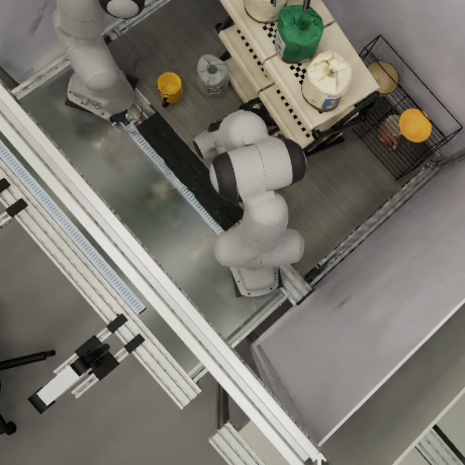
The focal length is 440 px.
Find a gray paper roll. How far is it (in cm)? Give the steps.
Position in the image: (216, 71)
Opposite edges: (212, 55), (212, 96)
Apparent size = 96 - 55 = 41 px
Actual size ≈ 14.2 cm
Distance from the camera = focal length * actual size / apparent size = 440 * 14.2 / 41 = 152.4 cm
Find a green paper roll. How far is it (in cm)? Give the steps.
Position in the image: (290, 27)
Opposite edges: (299, 5), (299, 63)
Apparent size = 63 - 5 = 58 px
Actual size ≈ 14.7 cm
Distance from the camera = focal length * actual size / apparent size = 440 * 14.7 / 58 = 111.5 cm
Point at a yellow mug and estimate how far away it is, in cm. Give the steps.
Position in the image: (169, 82)
Opposite edges: (166, 71), (174, 102)
Apparent size = sqrt((174 - 166)^2 + (102 - 71)^2) = 32 px
Actual size ≈ 10.8 cm
Distance from the camera = focal length * actual size / apparent size = 440 * 10.8 / 32 = 148.5 cm
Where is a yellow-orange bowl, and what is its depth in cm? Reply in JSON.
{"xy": [412, 131], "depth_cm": 159.5}
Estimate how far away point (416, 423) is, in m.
0.723
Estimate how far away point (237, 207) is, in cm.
161.5
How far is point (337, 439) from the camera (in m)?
0.868
